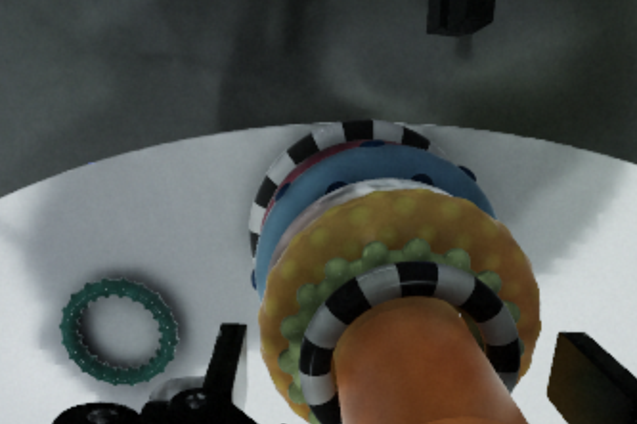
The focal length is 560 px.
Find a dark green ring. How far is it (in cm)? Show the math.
Position in the image: (138, 295)
Edge pixels: (71, 297), (166, 365)
Span in the image = sqrt((166 - 71)^2 + (365 - 297)^2) = 117 px
Actual span ≈ 6.0 cm
Distance = focal length * actual span / span in the image = 560 * 6.0 / 117 = 28.7 cm
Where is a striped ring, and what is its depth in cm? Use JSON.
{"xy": [439, 283], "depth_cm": 13.9}
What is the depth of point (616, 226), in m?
0.28
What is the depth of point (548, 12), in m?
1.14
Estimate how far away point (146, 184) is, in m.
0.27
